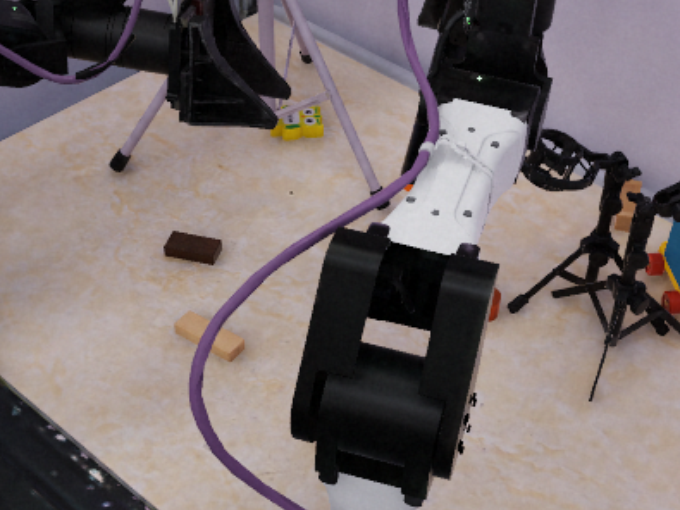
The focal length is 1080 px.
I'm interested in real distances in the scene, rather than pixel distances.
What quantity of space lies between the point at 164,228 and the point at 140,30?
0.37 metres

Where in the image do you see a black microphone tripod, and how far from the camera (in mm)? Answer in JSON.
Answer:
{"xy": [618, 164], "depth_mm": 1106}

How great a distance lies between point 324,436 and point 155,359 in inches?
23.62

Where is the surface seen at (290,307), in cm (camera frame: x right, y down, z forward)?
(-5.6, 5.9, 122.5)

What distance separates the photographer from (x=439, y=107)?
0.72m

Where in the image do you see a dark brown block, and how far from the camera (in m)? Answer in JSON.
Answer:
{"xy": [210, 245], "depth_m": 1.277}

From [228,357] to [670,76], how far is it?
62.2 centimetres

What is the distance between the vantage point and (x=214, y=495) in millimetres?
1041

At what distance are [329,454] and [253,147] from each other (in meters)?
0.88

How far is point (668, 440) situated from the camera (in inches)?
42.99

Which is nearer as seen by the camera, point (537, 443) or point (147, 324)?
point (537, 443)

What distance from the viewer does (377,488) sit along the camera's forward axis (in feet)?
2.03

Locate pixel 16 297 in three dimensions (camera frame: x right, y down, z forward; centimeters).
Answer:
(-35.8, 4.7, 123.2)

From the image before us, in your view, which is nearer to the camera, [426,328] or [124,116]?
[426,328]

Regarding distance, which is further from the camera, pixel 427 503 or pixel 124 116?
pixel 124 116

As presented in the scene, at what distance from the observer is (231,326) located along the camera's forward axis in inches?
47.35

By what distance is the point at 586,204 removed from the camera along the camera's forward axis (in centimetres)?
136.8

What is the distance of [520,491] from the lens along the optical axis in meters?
1.04

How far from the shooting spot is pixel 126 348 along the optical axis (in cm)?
117.7
